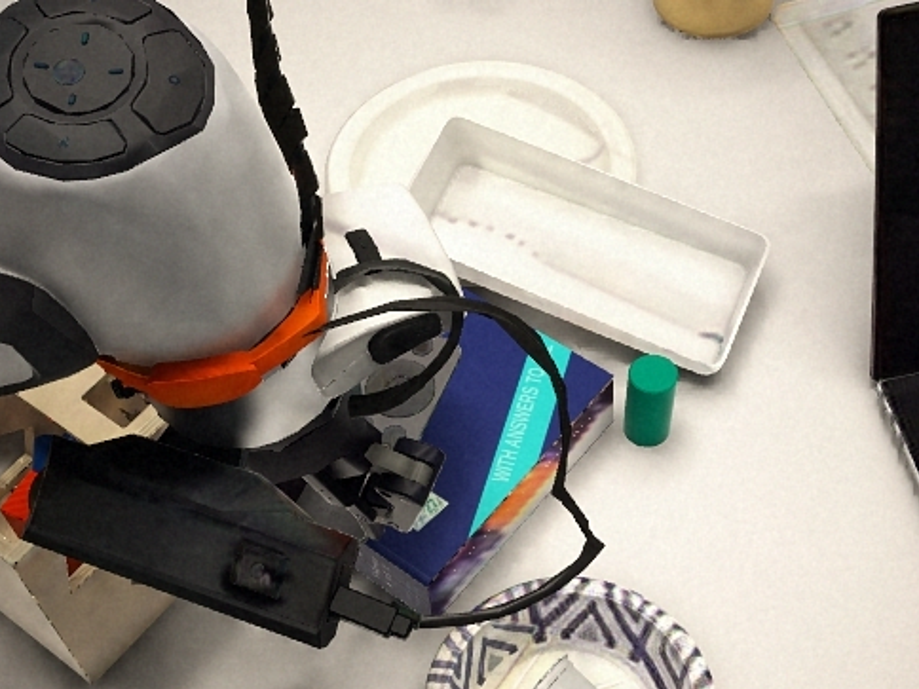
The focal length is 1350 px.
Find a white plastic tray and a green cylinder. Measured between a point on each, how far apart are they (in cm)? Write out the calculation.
White plastic tray: at (627, 293), depth ≈ 88.8 cm
Green cylinder: at (652, 424), depth ≈ 81.4 cm
Difference in the image plane ≈ 8.8 cm
Depth difference = 88.8 - 81.4 = 7.4 cm
Total distance = sqrt(difference in the image plane^2 + depth difference^2) = sqrt(8.8^2 + 7.4^2) = 11.5 cm
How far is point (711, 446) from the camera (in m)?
0.83
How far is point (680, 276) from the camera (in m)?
0.89
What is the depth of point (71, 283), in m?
0.41
